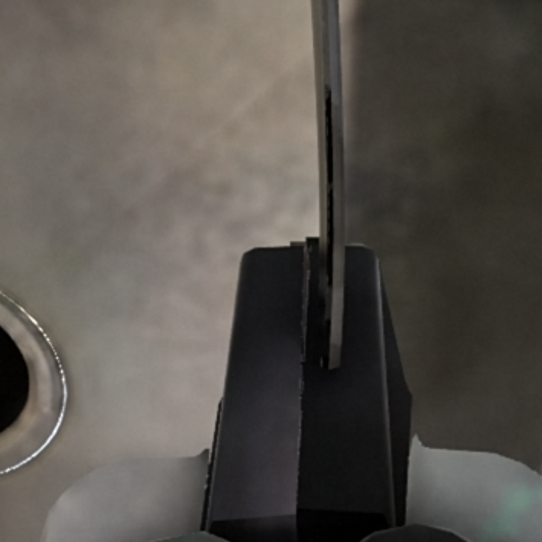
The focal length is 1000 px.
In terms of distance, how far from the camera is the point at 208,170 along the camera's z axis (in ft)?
1.302

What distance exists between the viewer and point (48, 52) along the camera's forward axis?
1.231 feet

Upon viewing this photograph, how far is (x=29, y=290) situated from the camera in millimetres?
437

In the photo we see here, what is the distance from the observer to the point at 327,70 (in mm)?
72

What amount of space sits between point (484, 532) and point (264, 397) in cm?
2.0

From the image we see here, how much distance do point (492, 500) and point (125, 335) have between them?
0.378 metres

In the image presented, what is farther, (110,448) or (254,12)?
(110,448)

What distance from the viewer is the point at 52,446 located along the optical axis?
48.4 cm

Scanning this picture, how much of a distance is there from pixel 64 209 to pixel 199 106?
75mm

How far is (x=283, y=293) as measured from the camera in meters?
0.093

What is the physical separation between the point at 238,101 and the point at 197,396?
146mm

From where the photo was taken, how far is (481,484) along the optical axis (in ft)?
0.251

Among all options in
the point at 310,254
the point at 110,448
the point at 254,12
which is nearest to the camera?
the point at 310,254

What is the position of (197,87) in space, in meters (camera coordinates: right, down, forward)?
(-0.028, -0.070, 0.378)

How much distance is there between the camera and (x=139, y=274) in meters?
0.427

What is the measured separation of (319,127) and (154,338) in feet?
1.218

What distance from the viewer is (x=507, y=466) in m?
0.078

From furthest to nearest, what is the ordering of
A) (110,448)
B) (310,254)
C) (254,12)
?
1. (110,448)
2. (254,12)
3. (310,254)

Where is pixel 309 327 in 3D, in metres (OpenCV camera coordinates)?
(0.003, 0.005, 0.088)

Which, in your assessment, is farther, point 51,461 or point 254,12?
point 51,461

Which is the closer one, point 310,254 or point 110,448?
point 310,254

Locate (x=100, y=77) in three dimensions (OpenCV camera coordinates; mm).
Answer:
(-65, -74, 379)

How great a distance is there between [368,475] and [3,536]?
1.567ft
